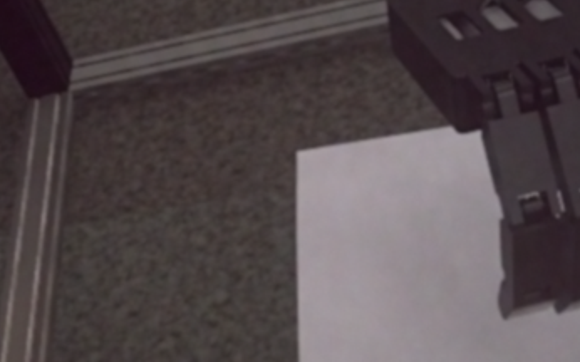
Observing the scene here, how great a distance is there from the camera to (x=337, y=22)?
234.5cm

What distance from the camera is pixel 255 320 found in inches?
79.92

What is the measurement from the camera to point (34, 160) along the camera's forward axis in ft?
7.630

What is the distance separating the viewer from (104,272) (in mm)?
2171

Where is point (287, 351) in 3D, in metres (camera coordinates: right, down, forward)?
(-0.004, 0.245, 1.980)

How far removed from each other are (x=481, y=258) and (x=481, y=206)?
55 mm

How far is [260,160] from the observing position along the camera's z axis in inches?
88.32

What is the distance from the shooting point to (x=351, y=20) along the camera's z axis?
2.341 meters

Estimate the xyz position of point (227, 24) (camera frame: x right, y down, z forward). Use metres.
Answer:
(-0.115, -0.287, 2.487)

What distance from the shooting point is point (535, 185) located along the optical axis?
74.4 centimetres

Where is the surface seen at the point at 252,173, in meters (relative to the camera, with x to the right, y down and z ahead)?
(-0.062, -0.012, 2.229)

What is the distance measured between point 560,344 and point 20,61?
149.5 cm

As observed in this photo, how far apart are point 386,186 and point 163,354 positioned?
893 mm

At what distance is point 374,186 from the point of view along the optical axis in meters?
1.228

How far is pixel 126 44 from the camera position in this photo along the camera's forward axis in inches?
99.50

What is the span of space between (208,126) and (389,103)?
1.031 ft

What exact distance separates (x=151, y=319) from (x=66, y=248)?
23.3cm

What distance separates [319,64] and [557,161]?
161.4 centimetres
